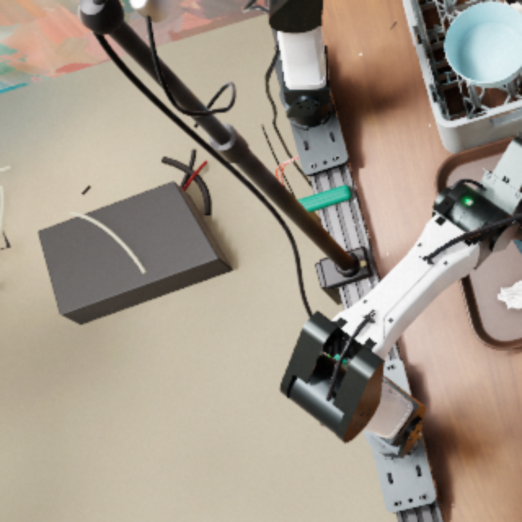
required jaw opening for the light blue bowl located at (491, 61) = 0.12 meters.
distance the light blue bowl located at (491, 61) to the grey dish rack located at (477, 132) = 0.10 meters.
